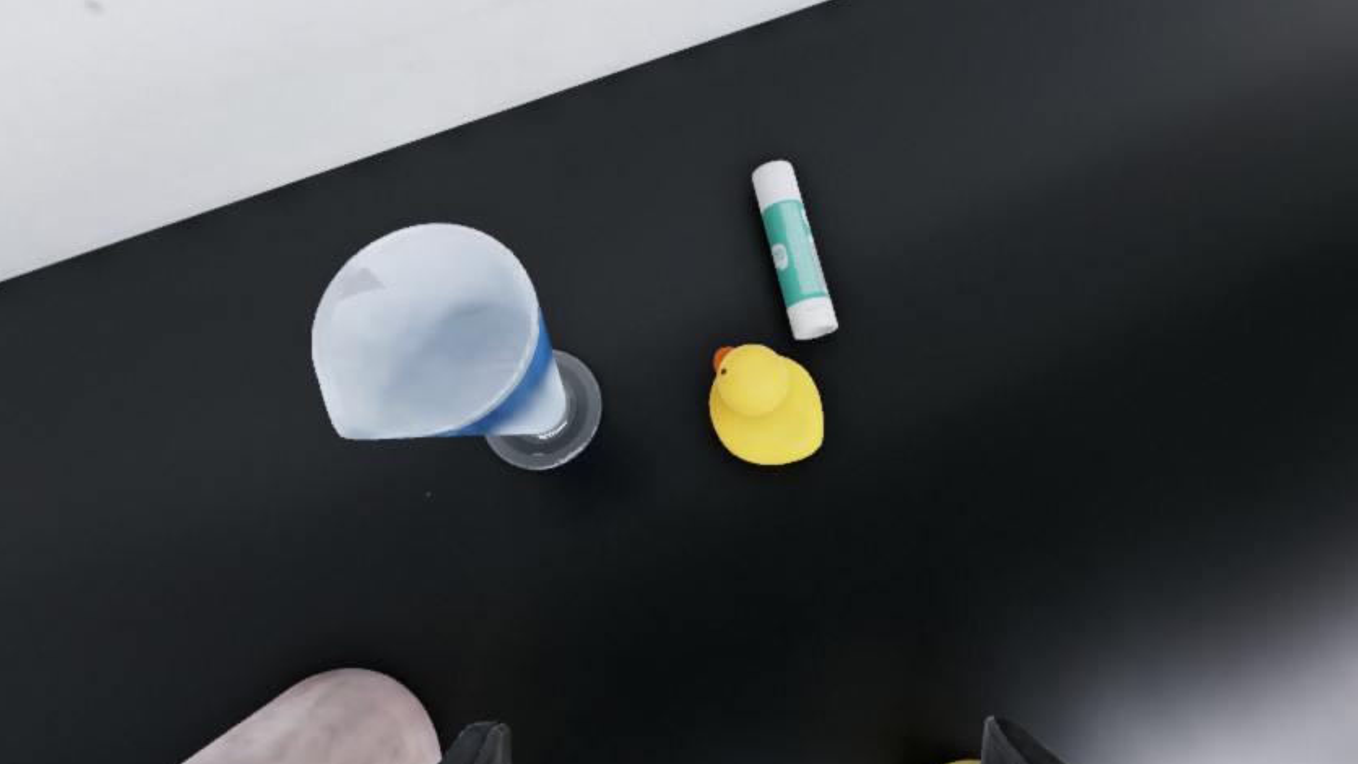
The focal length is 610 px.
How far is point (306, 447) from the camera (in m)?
0.255
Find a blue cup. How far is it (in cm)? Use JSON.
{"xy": [491, 371], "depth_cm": 22.9}
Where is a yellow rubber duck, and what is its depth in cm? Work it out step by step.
Position in the image: (746, 384)
Endpoints: (710, 403), (820, 403)
Apparent span = 820 − 710 = 110 px
Real span ≈ 4.4 cm
Depth = focal length × real span ÷ apparent span = 610 × 4.4 ÷ 110 = 24.4 cm
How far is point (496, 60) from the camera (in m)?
0.282
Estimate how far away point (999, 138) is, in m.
0.308
